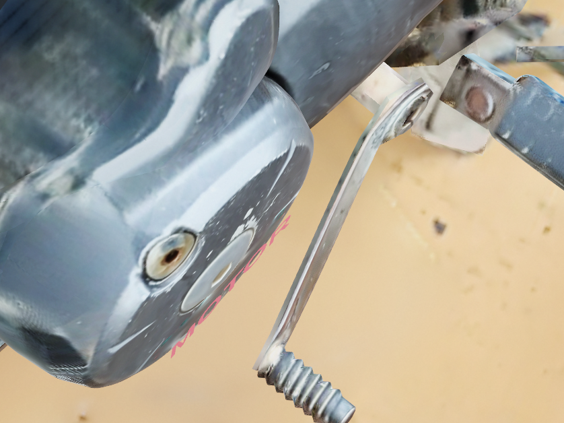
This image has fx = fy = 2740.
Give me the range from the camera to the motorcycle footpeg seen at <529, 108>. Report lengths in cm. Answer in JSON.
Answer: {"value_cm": 116.0}
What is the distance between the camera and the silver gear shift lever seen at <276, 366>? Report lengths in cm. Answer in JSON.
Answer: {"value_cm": 113.4}
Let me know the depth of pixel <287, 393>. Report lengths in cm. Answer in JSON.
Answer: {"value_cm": 113.3}
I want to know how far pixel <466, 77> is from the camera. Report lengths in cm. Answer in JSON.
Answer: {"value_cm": 116.6}
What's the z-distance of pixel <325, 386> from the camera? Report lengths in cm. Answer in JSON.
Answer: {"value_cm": 113.0}
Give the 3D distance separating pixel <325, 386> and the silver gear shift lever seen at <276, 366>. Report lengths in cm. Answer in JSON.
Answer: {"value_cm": 2.2}
